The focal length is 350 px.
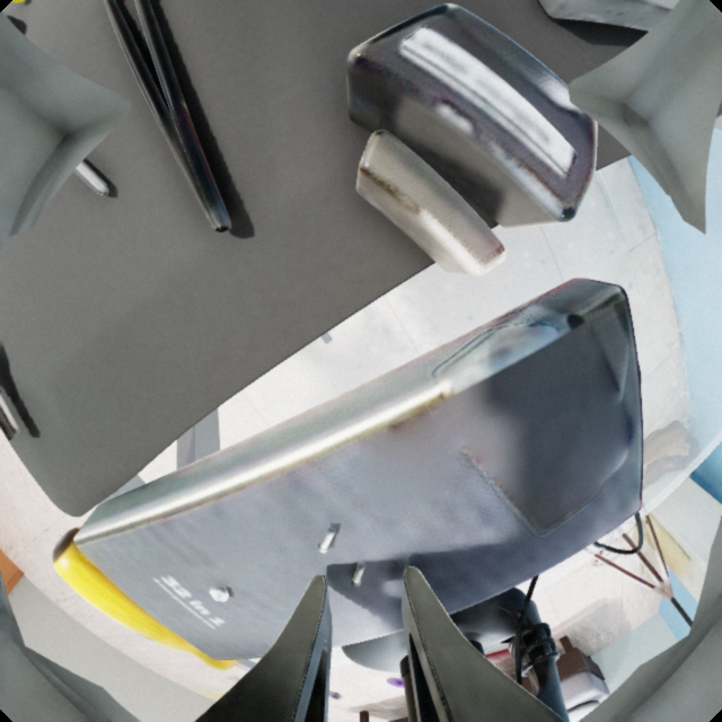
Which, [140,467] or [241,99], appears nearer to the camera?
[241,99]

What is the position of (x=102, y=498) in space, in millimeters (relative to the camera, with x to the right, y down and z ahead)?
(-113, 60, 113)

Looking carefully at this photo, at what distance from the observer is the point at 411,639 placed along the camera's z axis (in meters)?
0.069

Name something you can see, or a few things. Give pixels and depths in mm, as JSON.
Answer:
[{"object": "tripod", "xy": [660, 590], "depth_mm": 780}, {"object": "black tweezers", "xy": [208, 197], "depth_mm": 75}]

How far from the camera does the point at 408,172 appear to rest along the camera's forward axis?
6.2cm

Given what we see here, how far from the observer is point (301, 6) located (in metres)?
0.066

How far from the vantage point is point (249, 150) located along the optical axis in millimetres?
81

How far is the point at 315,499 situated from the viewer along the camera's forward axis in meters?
0.083

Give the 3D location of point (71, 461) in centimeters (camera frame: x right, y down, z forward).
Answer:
(-12.5, 4.4, 10.8)

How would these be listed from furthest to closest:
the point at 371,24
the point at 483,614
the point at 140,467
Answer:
1. the point at 483,614
2. the point at 140,467
3. the point at 371,24

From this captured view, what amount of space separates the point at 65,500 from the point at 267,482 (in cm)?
12.9

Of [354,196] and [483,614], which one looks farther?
[483,614]

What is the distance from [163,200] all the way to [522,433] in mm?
120

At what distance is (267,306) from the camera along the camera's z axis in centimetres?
9.4

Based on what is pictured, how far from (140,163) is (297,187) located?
5.2cm

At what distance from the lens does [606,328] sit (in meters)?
0.074

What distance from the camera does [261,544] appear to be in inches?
3.47

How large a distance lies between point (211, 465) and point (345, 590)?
0.060 m
